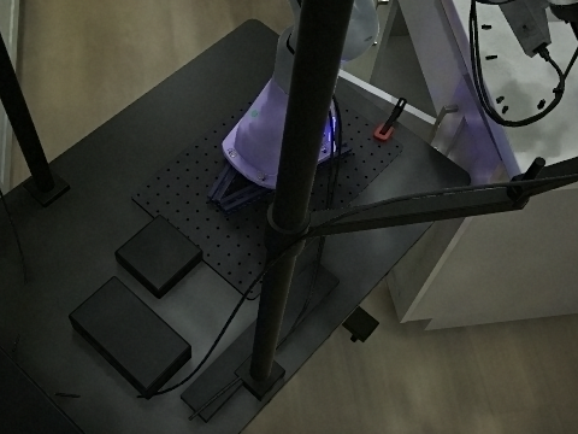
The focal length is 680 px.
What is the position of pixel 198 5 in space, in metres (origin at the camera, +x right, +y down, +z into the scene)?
(-0.345, -0.801, 2.572)

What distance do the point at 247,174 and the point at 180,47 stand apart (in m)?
1.379

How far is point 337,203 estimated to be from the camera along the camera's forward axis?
1.278m

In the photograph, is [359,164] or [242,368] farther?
[359,164]

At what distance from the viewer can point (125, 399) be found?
1.060 metres

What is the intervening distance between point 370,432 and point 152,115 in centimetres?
102.9

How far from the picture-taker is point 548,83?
123.9cm

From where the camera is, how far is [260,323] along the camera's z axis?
2.891ft

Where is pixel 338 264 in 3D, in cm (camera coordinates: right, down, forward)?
(8.9, 8.5, 122.2)

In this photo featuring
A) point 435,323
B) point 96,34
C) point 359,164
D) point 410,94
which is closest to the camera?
point 359,164

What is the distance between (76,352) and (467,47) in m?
0.883

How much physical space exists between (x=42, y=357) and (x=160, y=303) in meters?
0.206

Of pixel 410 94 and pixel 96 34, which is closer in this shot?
pixel 410 94

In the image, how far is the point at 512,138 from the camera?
1.167m

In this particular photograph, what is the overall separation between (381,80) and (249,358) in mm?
1434

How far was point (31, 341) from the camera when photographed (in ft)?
3.569

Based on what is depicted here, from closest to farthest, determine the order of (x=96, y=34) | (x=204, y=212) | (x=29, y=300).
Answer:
(x=29, y=300), (x=204, y=212), (x=96, y=34)

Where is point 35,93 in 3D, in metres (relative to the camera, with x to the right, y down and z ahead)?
(-0.862, -0.420, 2.288)

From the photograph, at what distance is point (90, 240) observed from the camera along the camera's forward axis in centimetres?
119.0

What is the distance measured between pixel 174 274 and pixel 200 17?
164.1cm

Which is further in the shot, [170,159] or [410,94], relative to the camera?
[410,94]

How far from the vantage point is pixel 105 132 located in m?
1.310

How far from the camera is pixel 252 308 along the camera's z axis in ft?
3.809
